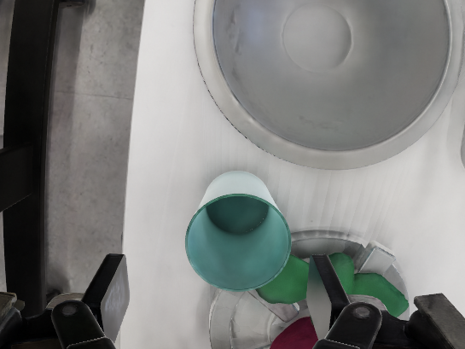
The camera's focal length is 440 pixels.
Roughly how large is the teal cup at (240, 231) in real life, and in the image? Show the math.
Real span: about 4.7 cm
Edge pixels: (189, 261), (278, 209)
Span in pixels = sqrt((278 - 189)^2 + (261 - 209)^2) = 103 px
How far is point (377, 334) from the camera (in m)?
0.11
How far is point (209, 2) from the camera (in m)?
0.24
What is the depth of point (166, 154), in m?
0.25
